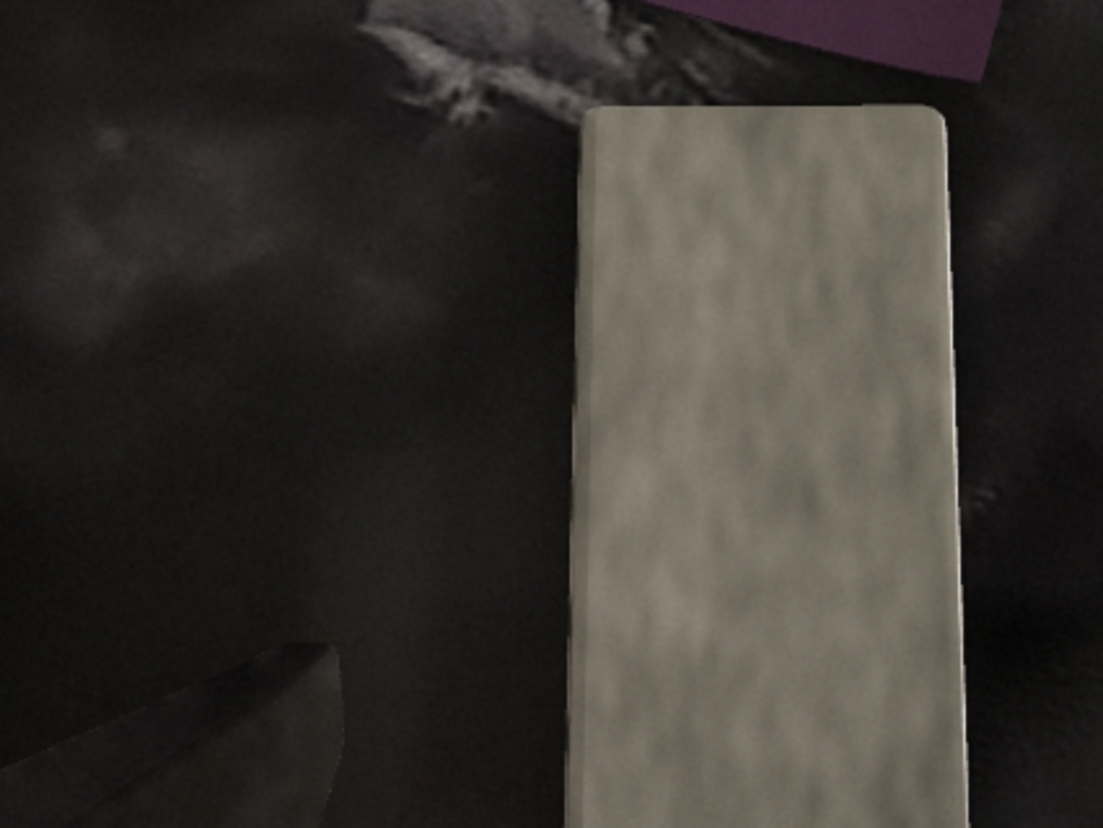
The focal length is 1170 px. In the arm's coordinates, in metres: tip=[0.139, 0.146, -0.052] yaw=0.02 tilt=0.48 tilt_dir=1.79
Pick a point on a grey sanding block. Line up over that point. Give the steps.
Grey sanding block: pixel (759, 474)
Going straight down, the gripper lands at: (823, 684)
Offset right in the image ≈ -0.007 m
Offset up in the image ≈ 0.027 m
Image right, in the arm's axes = (cos(yaw), sin(yaw)) = (cos(0.02), sin(0.02)) = (1.000, 0.020)
Image up, in the arm's axes = (-sin(yaw), cos(yaw)) = (-0.020, 1.000)
Move = offset right × image right + offset up × image up = -0.007 × (1.000, 0.020) + 0.027 × (-0.020, 1.000) = (-0.008, 0.027) m
Target = tip + move = (0.139, 0.146) + (-0.008, 0.027) = (0.131, 0.173) m
Distance to move = √((-0.008)² + 0.027²) = 0.028 m
Lined up before the move (within 0.02 m)? 0.028 ≥ 0.02, so no
